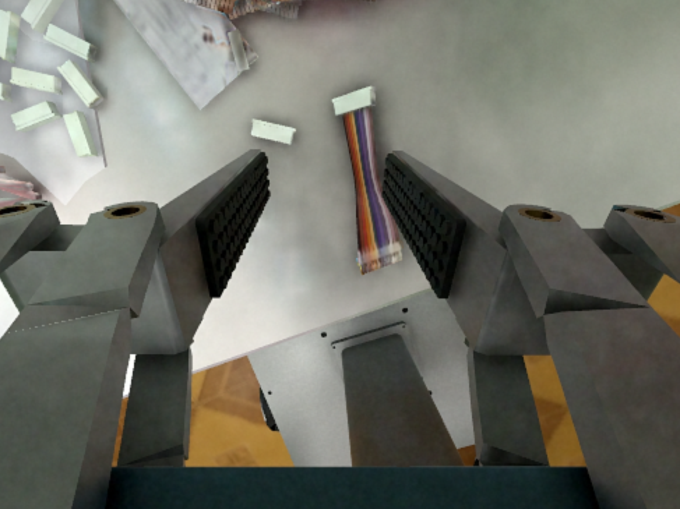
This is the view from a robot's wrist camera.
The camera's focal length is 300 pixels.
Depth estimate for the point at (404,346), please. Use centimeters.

Around 62.3cm.

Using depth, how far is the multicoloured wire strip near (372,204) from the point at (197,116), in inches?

About 4.0in, straight-line.

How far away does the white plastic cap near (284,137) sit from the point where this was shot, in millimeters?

Roughly 149mm from the viewpoint.

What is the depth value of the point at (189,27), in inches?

Approximately 5.4in.

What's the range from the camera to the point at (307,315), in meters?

0.180m.

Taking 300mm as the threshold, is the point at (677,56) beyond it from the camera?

no

